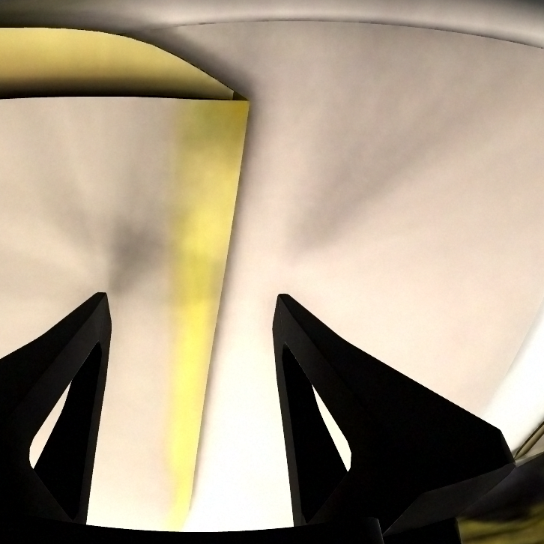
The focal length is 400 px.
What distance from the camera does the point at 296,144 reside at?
0.345ft

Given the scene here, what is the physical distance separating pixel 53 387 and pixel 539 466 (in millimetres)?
484

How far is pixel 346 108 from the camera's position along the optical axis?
10.1cm

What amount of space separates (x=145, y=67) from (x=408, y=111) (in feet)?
0.241

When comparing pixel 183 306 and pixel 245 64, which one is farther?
pixel 183 306

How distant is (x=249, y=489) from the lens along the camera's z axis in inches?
9.31

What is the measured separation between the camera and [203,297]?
0.124m

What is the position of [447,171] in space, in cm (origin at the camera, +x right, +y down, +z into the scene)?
(5.8, -3.0, 11.9)

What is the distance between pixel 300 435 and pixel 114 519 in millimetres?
236

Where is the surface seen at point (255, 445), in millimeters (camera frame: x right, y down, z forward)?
(-5, 92, 198)

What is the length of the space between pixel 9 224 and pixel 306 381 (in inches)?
3.72

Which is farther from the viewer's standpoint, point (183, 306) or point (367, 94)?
point (183, 306)

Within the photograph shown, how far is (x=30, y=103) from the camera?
0.077 m

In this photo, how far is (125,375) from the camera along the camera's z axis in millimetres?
139

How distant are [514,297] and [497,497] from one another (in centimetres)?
32.5

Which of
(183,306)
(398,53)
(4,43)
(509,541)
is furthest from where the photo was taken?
(509,541)

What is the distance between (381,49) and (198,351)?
0.113 meters

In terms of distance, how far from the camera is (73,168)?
8.9cm

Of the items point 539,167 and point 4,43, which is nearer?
point 4,43

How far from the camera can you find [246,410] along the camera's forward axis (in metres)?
0.176

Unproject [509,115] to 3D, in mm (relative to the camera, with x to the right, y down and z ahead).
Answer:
(82, -48, 111)

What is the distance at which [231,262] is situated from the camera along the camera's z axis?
0.410 feet

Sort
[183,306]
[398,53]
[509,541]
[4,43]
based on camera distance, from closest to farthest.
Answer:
[4,43]
[398,53]
[183,306]
[509,541]
